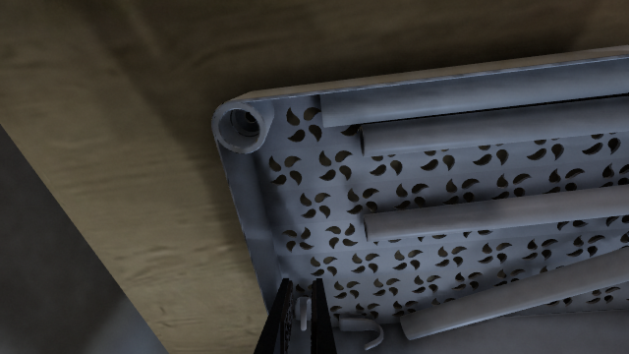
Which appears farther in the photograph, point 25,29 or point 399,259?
point 399,259

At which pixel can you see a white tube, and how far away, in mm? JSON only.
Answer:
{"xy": [474, 130], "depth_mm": 123}

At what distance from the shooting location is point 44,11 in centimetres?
12.2

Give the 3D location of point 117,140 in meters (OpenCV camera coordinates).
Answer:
(-0.112, -0.021, 0.150)

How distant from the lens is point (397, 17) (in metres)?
0.121

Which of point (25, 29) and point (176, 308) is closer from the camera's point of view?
point (25, 29)

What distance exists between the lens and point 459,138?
12.4 cm

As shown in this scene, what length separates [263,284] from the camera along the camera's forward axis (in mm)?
152

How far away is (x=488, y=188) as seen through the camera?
0.155 meters

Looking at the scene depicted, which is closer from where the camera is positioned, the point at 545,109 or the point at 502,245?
the point at 545,109

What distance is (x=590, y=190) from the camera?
0.147 m

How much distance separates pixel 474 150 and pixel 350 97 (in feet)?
0.260

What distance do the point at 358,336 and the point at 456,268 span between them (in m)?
0.093

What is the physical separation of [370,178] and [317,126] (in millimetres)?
43

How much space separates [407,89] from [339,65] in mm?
36

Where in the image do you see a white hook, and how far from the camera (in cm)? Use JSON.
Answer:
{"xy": [344, 323], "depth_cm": 20.4}

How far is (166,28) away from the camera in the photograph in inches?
4.88

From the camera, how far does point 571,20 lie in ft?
0.395

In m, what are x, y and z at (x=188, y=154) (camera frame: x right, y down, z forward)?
(-0.074, -0.013, 0.153)
